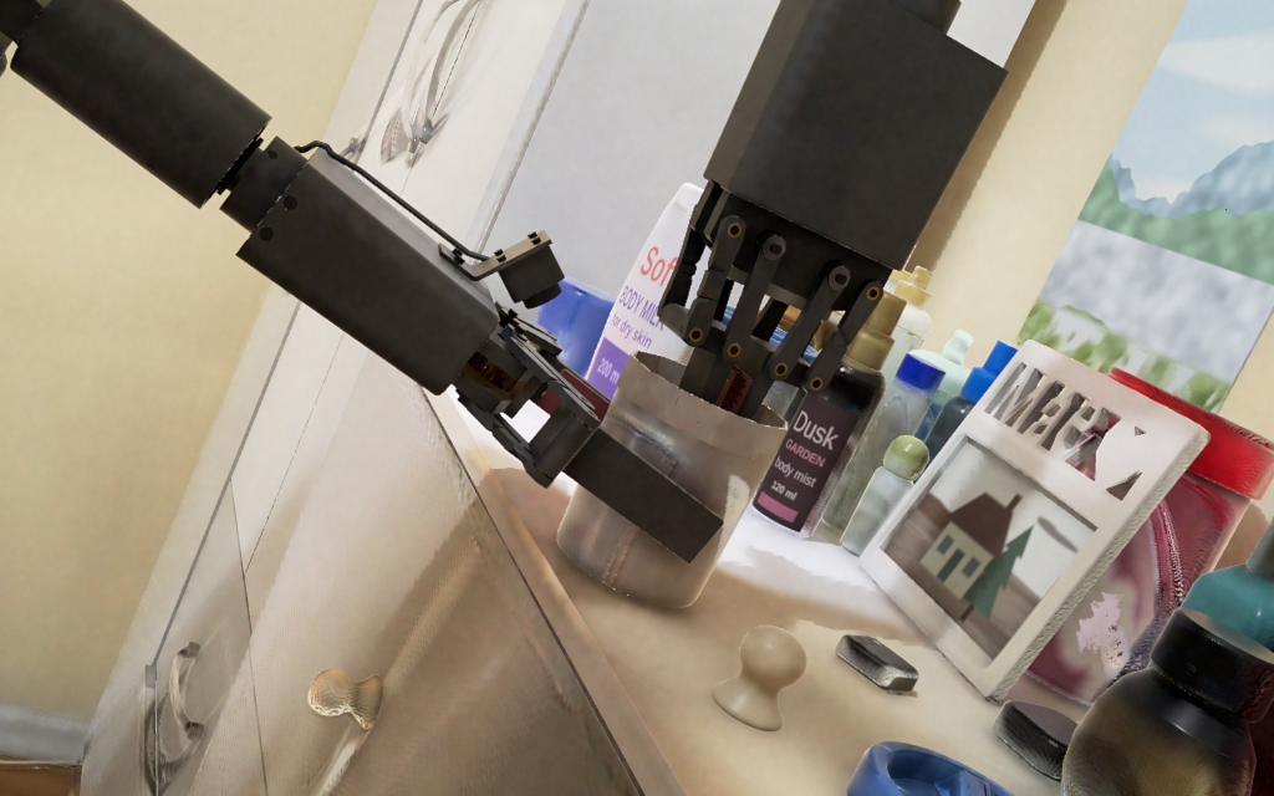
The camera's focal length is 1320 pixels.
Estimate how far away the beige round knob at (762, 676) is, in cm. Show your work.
True size ≈ 3.7 cm
Opposite edges: (740, 721), (785, 630)
Apparent size = √((785 − 740)² + (721 − 630)²) = 102 px
Depth = focal length × true size ÷ apparent size = 1320 × 3.7 ÷ 102 = 47.9 cm
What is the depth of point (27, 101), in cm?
159.6
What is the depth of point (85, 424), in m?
1.75
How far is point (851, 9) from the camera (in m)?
0.51
